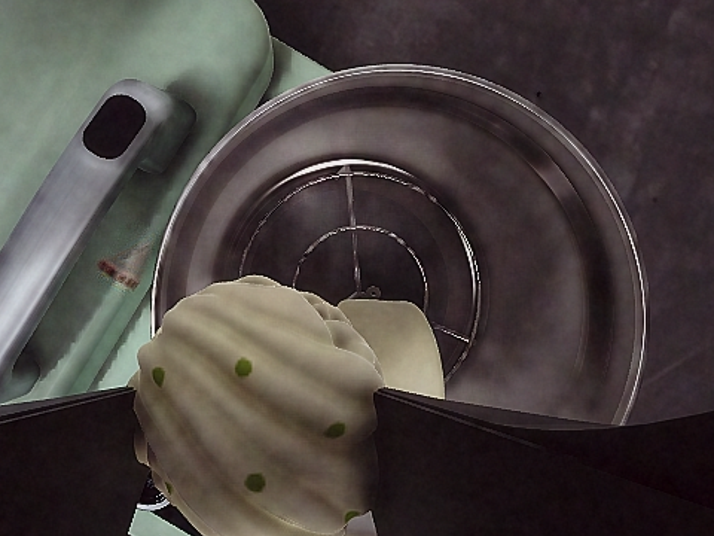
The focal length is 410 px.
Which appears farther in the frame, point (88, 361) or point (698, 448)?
point (88, 361)

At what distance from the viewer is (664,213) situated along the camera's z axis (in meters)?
0.322

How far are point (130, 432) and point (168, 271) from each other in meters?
0.064

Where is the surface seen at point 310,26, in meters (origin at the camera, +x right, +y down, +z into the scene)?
(-0.034, -0.161, 0.264)

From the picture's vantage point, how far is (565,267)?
17.5cm

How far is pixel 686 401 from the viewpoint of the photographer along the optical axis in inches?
12.94

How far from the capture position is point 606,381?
162 millimetres

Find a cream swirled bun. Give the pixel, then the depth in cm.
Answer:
(275, 468), 7.2 cm

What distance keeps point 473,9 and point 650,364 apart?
262 mm

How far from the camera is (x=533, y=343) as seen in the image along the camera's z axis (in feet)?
0.632

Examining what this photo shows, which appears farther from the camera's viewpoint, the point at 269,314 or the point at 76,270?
the point at 76,270

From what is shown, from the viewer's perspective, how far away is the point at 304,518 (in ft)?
0.240

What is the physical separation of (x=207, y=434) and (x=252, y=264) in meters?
0.145

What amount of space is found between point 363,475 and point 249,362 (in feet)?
0.096

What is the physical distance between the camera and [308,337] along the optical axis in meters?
0.079

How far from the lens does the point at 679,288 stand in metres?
0.326

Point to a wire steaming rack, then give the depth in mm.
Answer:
(348, 171), 185 mm

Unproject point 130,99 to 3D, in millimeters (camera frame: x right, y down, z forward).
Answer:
(-80, -59, 128)

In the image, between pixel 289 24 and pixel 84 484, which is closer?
pixel 84 484
